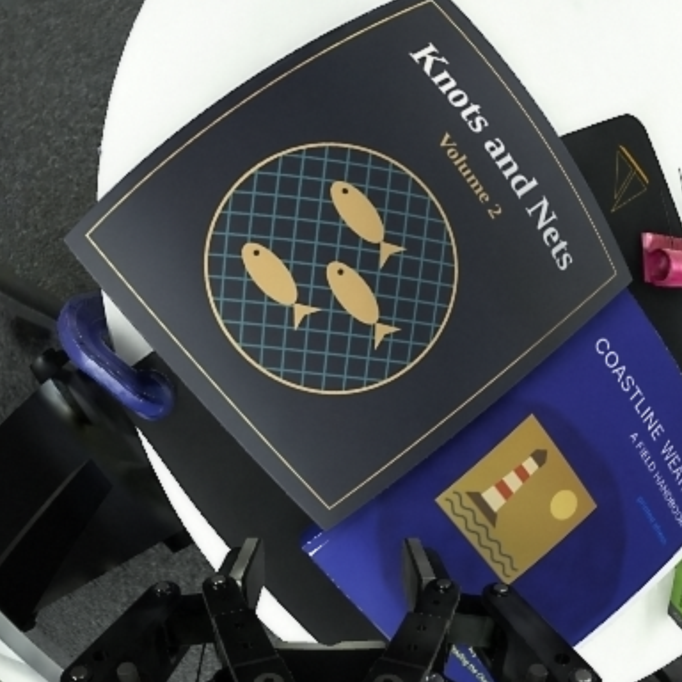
true distance the pink tube at [658, 254] to the spot at pixel [469, 114]	18.7 centimeters
the spot at pixel [668, 640] vs the pink tube at [658, 254] nearer camera	the pink tube at [658, 254]
the dark book at [290, 276] to the blue clamp at [87, 331] dist	13.5 centimeters
further back: the blue clamp at [87, 331] or the dark book at [290, 276]	the blue clamp
